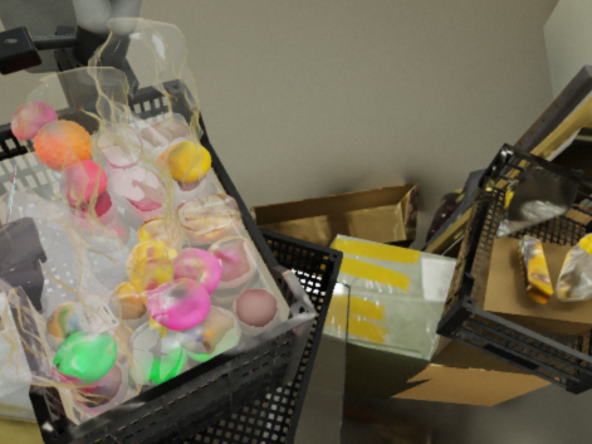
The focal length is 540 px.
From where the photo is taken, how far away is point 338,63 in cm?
248.2

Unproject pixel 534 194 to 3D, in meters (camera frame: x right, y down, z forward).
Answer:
(0.492, -0.057, 1.042)

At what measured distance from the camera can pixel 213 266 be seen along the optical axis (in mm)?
634

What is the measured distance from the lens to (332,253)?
37.31 inches

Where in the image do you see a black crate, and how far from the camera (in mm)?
(53,425), 528 mm

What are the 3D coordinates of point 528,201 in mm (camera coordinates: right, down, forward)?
(473, -41, 1030)

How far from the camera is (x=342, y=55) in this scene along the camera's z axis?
98.85 inches

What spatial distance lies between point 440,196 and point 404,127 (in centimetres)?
37.6

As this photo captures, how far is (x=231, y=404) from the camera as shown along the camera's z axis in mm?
762

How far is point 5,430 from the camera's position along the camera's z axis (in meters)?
0.901

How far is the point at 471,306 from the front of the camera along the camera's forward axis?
881 millimetres

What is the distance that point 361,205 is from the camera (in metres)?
1.910

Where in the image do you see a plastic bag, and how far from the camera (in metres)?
[112, 301], 0.485 metres
